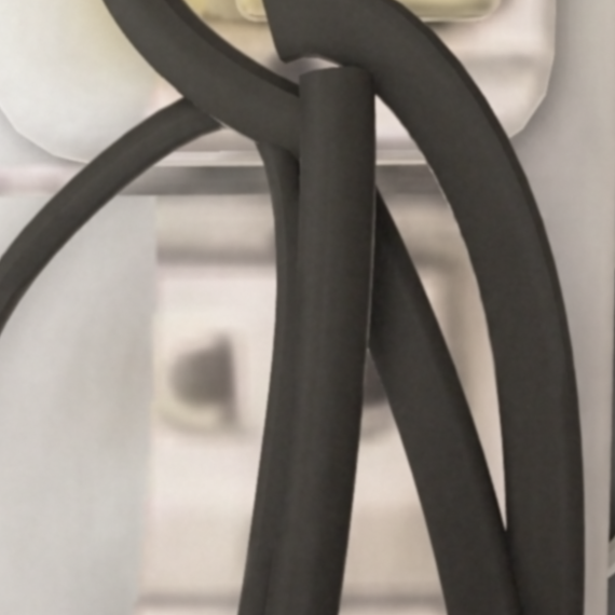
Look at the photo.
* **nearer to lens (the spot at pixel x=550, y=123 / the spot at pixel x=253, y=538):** The spot at pixel x=253, y=538
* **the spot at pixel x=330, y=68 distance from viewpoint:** 3.5 in
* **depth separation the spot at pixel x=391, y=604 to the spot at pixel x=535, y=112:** 1.0 in
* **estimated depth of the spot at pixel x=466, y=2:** 5.2 in
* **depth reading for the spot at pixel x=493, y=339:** 3.7 in
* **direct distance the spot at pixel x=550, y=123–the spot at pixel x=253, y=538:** 3.3 in
